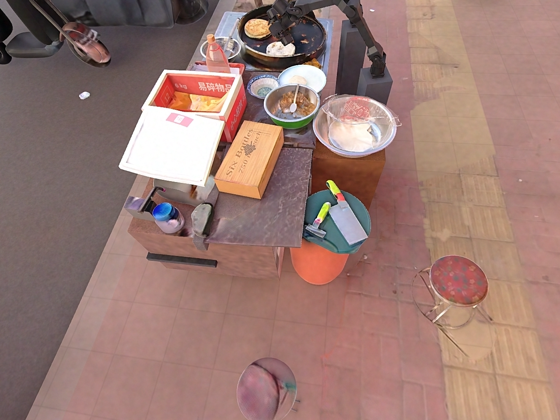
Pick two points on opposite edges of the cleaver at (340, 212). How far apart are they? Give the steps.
True size ≈ 9.1 cm
Edges: (332, 218), (350, 207)
Apparent size = √((350 - 332)² + (218 - 207)²) = 21 px
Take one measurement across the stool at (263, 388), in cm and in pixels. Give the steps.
True size ≈ 26.0 cm
Edges: (237, 388), (296, 388)
Apparent size = 296 - 237 = 59 px
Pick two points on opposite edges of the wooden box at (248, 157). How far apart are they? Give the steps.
True size ≈ 21.2 cm
Edges: (228, 149), (273, 168)
Apparent size = √((273 - 228)² + (168 - 149)²) = 49 px
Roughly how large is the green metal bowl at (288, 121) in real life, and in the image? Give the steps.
True size ≈ 25.9 cm
Edges: (272, 119), (313, 89)
Apparent size = √((313 - 272)² + (119 - 89)²) = 51 px
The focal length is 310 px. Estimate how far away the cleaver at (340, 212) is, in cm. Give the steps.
Distance = focal length · true size / apparent size = 310 · 9.1 / 21 = 134.3 cm
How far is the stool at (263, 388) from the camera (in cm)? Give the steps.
Distance = focal length · true size / apparent size = 310 · 26.0 / 59 = 136.6 cm
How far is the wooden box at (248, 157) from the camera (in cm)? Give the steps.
Distance = focal length · true size / apparent size = 310 · 21.2 / 49 = 134.1 cm
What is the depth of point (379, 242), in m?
1.950
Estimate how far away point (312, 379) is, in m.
1.579
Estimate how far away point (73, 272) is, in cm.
210.5
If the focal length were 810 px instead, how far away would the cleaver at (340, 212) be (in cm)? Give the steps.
Distance = focal length · true size / apparent size = 810 · 9.1 / 21 = 351.0 cm
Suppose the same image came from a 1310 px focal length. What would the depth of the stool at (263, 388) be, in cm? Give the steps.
Distance = focal length · true size / apparent size = 1310 · 26.0 / 59 = 577.3 cm
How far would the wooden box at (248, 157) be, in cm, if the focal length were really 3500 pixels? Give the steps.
Distance = focal length · true size / apparent size = 3500 · 21.2 / 49 = 1514.3 cm
